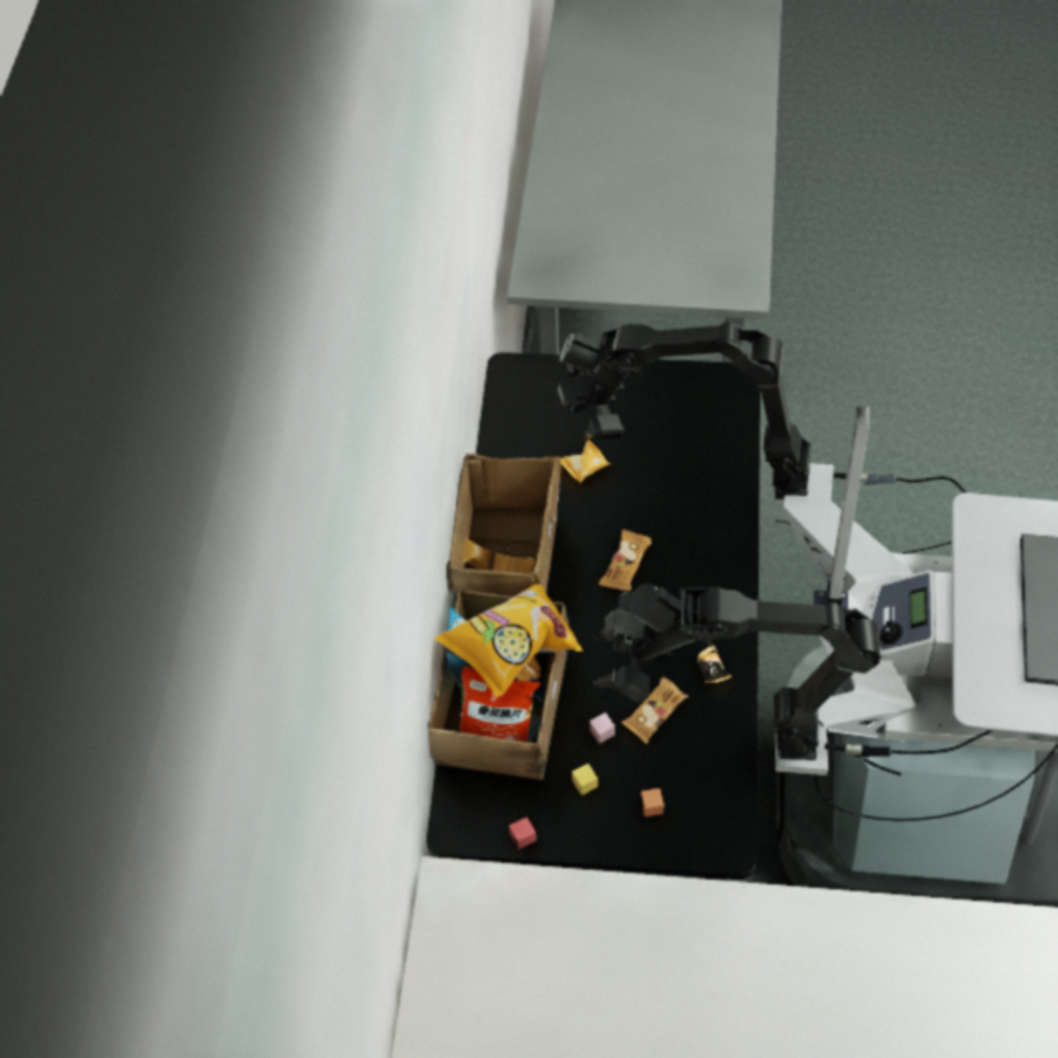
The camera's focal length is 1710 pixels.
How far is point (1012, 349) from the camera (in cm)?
462.5
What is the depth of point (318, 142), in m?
1.930
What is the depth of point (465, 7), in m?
3.149
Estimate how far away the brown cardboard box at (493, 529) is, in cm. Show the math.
Physical span ≈ 19.4 cm
Opposite edges: (453, 526), (553, 535)
Span in the image = √((553 − 453)² + (535 − 526)²) = 100 px
Distance from the camera = focal length × physical span / span in the image = 1710 × 19.4 / 100 = 331.7 cm
